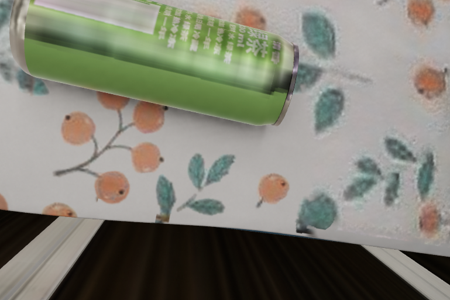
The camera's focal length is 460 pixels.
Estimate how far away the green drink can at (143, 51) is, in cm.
23.5
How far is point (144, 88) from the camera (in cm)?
25.3
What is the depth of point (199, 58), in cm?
24.7
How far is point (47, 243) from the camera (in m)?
0.426
